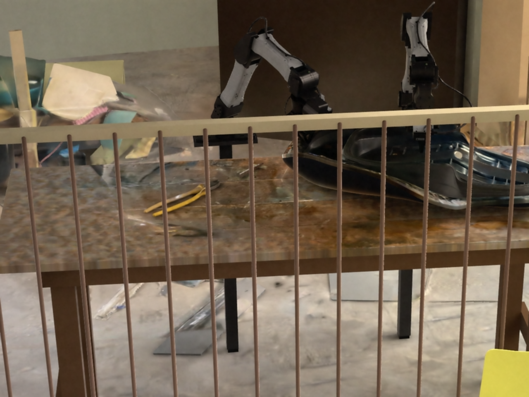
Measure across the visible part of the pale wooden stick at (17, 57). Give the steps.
Actual size ≈ 35.0 cm
Edge pixels: (14, 29), (25, 110)
Size in pixels = √((25 - 14)² + (110 - 29)²) = 82 px
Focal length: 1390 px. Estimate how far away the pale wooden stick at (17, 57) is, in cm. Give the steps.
Depth = focal length · actual size / size in pixels = 1390 · 35.0 / 82 = 593.3 cm
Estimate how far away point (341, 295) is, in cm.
527.9
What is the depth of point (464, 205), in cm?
405.7
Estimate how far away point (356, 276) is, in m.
5.403
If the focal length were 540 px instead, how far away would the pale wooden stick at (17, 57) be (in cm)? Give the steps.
Depth = focal length · actual size / size in pixels = 540 · 35.0 / 82 = 230.5 cm
